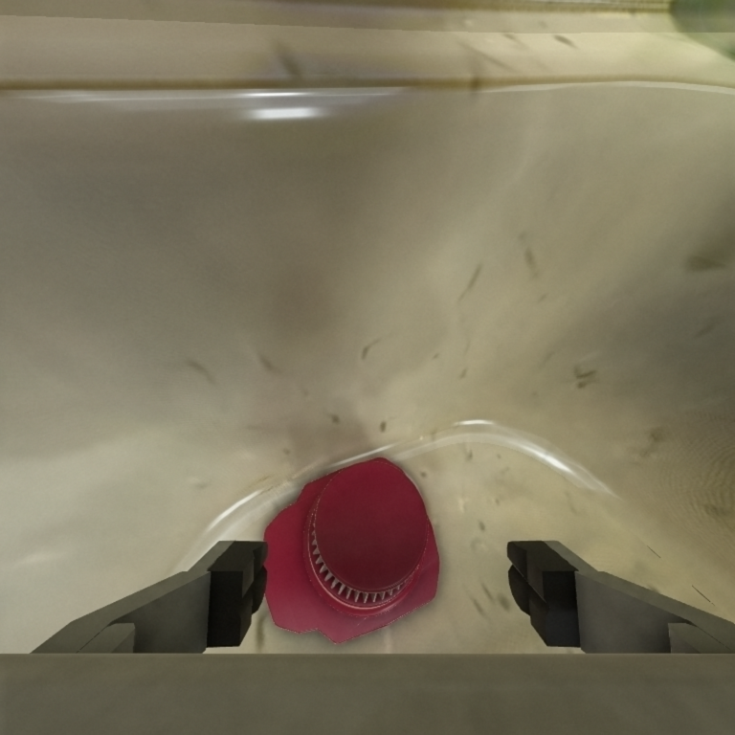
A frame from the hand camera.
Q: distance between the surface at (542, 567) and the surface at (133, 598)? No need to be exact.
About 4 inches
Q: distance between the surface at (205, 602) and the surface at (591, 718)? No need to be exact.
About 3 inches
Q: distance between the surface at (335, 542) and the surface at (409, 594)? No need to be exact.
About 4 inches
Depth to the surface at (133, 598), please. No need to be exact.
About 2 inches
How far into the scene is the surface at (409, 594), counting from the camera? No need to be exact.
About 7 inches
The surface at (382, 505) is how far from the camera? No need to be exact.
About 4 inches
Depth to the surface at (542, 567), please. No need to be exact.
About 3 inches
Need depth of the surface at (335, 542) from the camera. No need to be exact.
About 4 inches
